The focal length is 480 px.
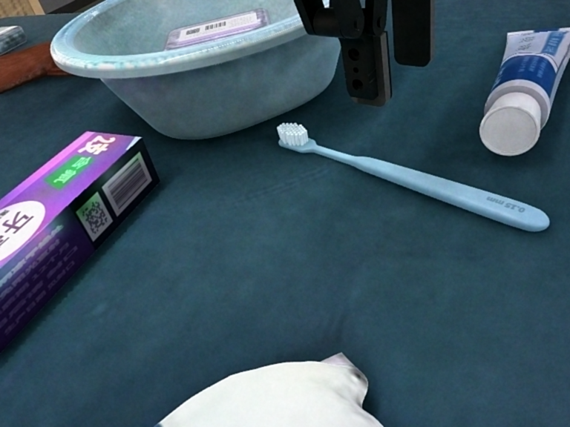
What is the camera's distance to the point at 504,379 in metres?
0.187

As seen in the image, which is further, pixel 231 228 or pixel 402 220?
pixel 231 228

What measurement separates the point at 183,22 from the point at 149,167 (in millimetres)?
232

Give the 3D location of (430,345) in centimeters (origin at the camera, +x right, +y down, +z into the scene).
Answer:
(6.3, 5.7, 20.4)

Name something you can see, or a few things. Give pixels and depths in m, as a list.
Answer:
- toothpaste tube [546, 52]: 0.324 m
- purple box [73, 224]: 0.280 m
- toothbrush [510, 212]: 0.245 m

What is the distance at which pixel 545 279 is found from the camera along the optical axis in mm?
219

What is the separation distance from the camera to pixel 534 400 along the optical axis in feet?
0.586

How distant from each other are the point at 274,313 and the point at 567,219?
0.515ft

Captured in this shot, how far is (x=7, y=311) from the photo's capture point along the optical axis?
0.248m

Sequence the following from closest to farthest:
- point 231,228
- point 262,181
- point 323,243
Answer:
point 323,243, point 231,228, point 262,181

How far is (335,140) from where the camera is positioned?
0.344 meters

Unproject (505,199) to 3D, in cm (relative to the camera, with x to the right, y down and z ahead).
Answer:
(11.7, -0.7, 25.2)

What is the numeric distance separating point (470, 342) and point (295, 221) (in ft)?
0.395

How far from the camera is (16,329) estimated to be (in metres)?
0.255

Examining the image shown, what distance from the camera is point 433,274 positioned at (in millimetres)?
233

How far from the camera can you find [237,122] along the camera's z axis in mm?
367

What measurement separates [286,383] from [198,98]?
229 mm
